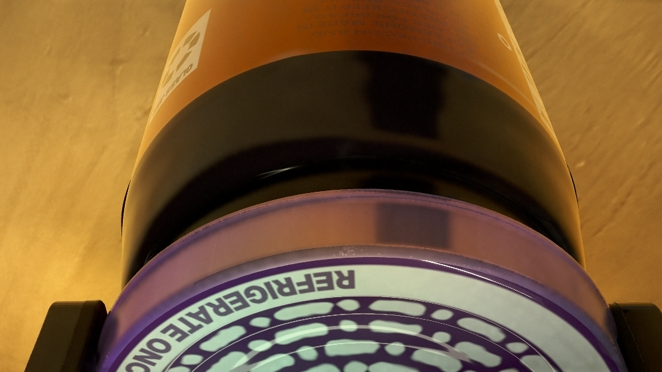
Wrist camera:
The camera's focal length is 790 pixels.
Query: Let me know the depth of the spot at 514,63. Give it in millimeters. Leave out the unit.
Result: 122
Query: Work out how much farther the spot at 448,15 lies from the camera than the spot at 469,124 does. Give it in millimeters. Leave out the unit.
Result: 21
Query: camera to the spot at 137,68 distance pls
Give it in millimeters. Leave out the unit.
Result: 254
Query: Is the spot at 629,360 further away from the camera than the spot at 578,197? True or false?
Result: False
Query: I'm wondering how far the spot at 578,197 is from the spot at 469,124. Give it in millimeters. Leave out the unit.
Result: 198
